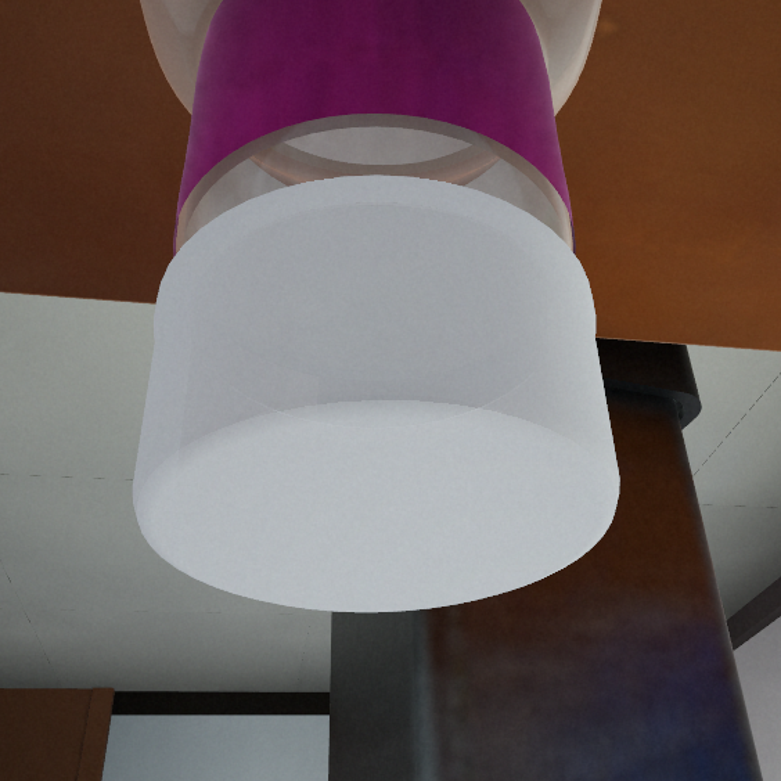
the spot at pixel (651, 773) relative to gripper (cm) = right: 9 / down: 24 / forward: 17
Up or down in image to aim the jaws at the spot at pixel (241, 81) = up
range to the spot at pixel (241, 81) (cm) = 8
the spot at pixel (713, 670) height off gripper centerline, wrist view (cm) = down: 23
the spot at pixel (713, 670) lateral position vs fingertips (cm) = right: 12
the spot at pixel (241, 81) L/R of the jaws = left
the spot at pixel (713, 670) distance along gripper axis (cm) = 21
